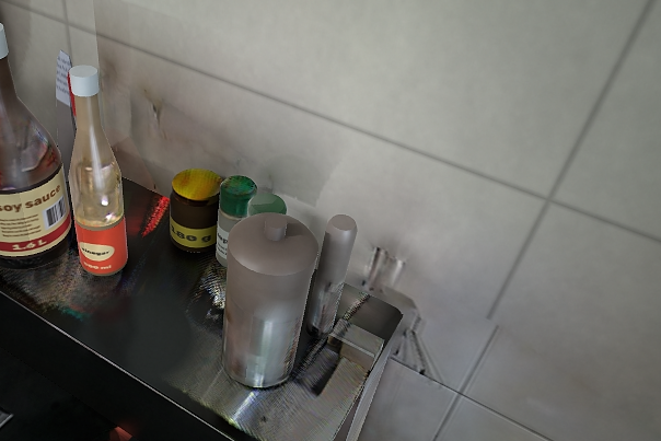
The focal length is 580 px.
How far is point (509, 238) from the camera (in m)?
0.57
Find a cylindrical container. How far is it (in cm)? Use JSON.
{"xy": [267, 346], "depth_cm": 55.0}
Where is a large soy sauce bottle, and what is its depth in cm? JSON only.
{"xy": [22, 164], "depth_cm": 60.6}
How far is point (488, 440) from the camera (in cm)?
73.3
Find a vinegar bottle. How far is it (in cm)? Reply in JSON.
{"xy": [94, 153], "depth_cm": 59.4}
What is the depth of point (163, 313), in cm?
66.0
